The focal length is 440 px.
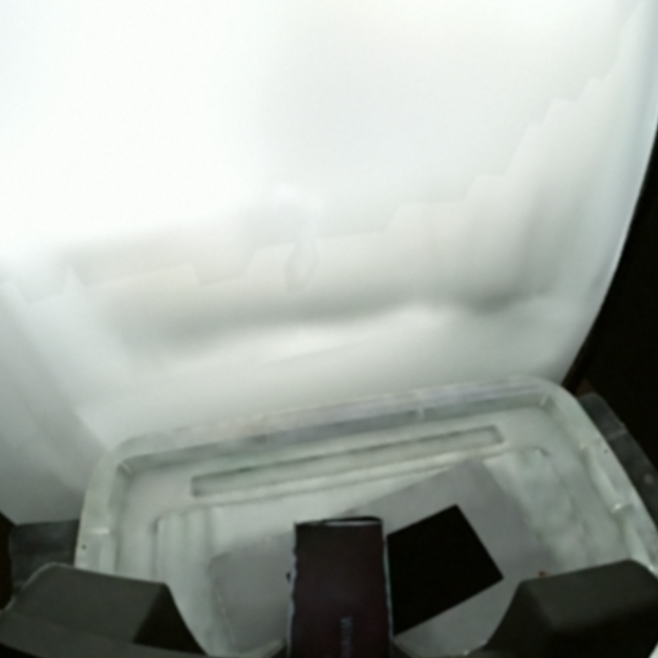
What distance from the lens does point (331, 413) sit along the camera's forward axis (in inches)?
12.06

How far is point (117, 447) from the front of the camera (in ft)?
0.924

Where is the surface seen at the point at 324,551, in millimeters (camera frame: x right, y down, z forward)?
(-2, 81, 145)

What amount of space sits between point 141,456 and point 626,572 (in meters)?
0.299

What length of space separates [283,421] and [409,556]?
13.4cm

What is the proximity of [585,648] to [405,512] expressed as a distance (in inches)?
7.96

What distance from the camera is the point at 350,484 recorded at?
0.273m

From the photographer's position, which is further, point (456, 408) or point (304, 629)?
point (456, 408)

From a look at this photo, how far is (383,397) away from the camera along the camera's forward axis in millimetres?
317

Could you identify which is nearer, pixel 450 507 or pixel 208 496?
pixel 450 507

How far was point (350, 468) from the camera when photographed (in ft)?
0.939

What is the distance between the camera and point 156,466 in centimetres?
28.0

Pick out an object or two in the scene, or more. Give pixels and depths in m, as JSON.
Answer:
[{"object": "small dark box", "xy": [343, 589], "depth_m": 0.132}]

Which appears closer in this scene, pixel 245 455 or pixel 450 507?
pixel 450 507

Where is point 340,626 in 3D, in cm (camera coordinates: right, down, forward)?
(0.3, 9.9, 12.1)

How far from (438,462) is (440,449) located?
14mm

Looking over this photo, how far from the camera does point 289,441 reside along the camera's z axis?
0.296m

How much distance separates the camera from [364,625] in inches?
4.78
